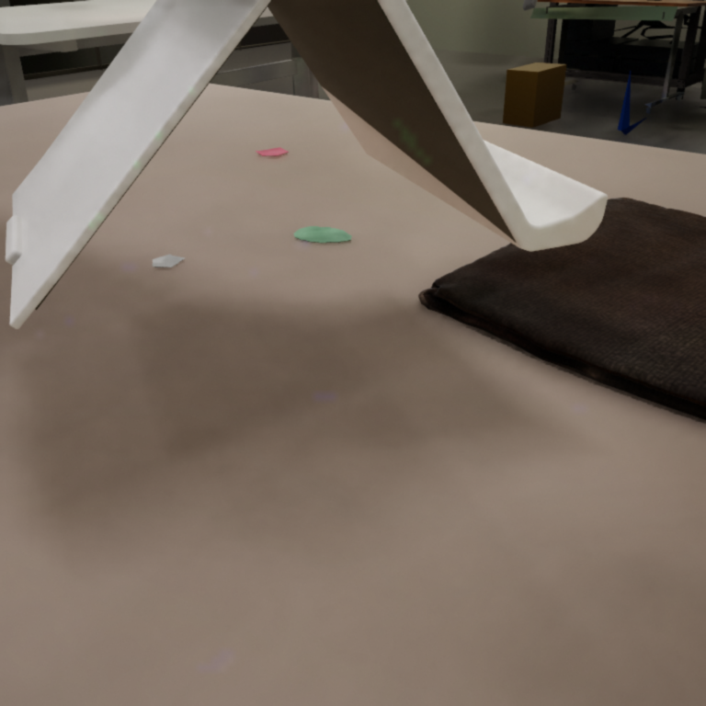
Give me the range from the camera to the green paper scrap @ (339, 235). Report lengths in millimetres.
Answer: 388 mm
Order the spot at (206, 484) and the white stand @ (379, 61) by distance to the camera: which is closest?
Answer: the white stand @ (379, 61)
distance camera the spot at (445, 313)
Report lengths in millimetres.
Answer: 308 mm
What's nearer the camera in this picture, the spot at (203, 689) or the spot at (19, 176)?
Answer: the spot at (203, 689)
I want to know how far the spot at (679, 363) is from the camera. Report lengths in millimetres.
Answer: 253 mm
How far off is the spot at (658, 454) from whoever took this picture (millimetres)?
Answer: 225 mm
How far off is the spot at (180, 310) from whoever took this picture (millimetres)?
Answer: 318 mm
